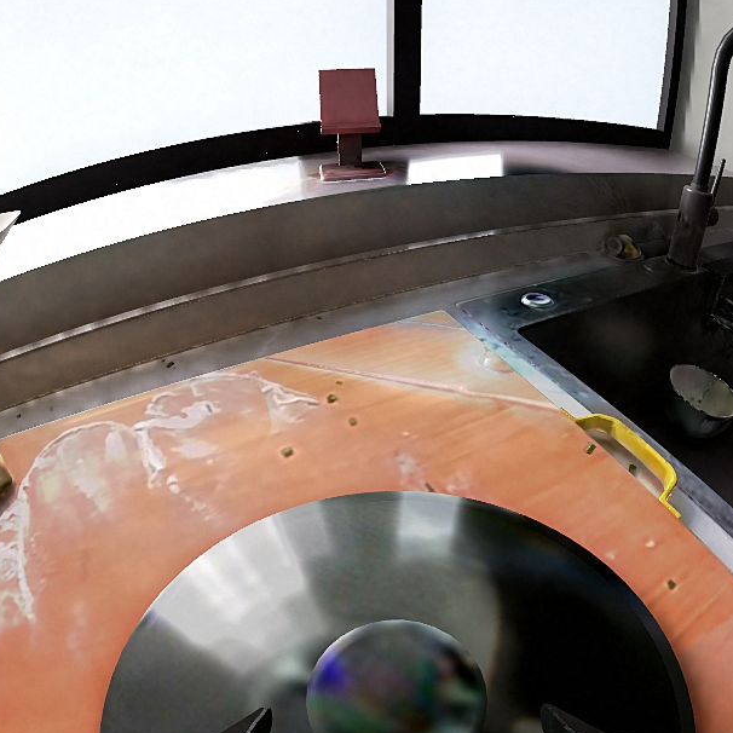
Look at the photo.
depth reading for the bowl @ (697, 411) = 0.516 m
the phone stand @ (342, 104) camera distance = 0.474 m
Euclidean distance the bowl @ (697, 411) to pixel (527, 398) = 0.378 m
